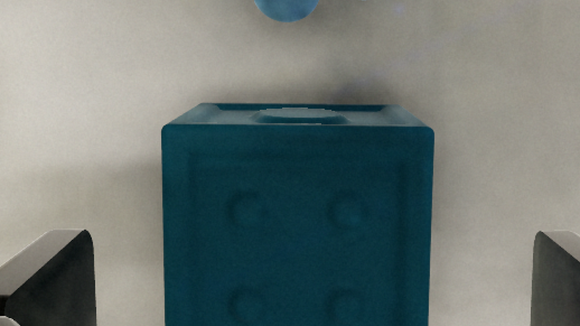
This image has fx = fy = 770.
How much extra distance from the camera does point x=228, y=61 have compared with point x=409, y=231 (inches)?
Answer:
Point x=228, y=61 sits 1.9 inches further back.
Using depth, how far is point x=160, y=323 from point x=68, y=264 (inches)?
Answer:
Just about 3.9 inches.
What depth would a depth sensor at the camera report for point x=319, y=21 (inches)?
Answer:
I'd say 7.9 inches.
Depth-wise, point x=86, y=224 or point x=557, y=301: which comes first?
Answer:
Point x=557, y=301 is the nearer one.
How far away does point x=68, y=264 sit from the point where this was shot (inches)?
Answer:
Roughly 4.7 inches.
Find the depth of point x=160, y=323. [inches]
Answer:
Point x=160, y=323 sits about 8.4 inches away.
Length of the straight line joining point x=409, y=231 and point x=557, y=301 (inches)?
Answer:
Best guess: 1.6 inches.
